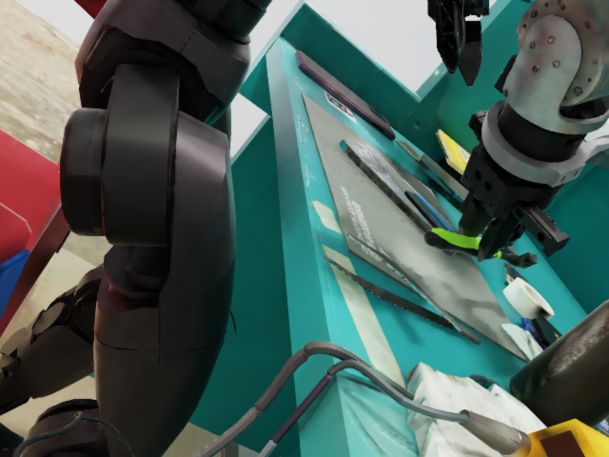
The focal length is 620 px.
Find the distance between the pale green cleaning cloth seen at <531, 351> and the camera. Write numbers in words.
Five hundred twenty millimetres
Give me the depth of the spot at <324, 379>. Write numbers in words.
Two hundred eighty-seven millimetres
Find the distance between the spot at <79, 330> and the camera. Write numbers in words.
Seven hundred sixty-seven millimetres
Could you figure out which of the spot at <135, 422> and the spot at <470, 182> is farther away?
The spot at <135, 422>
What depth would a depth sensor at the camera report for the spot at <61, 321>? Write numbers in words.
Seven hundred seventy millimetres
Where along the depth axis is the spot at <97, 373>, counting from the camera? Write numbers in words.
Four hundred eighty-six millimetres
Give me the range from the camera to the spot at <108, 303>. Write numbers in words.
Four hundred fifty-seven millimetres
